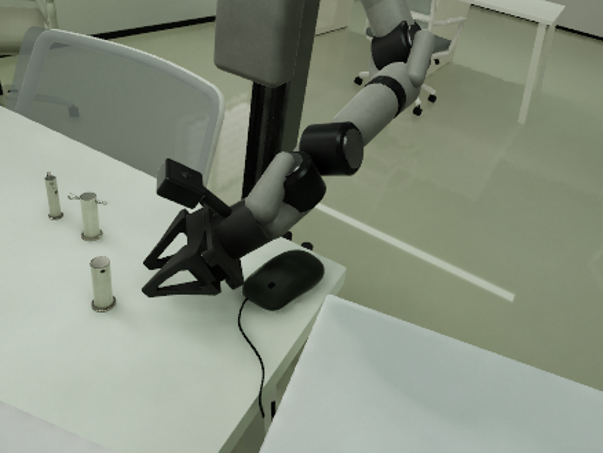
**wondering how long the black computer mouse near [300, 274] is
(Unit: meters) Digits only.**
0.104

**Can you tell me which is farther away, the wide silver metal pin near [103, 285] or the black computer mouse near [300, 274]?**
black computer mouse

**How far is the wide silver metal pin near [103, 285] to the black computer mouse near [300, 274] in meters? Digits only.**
0.224

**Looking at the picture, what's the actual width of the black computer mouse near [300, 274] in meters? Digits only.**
0.057

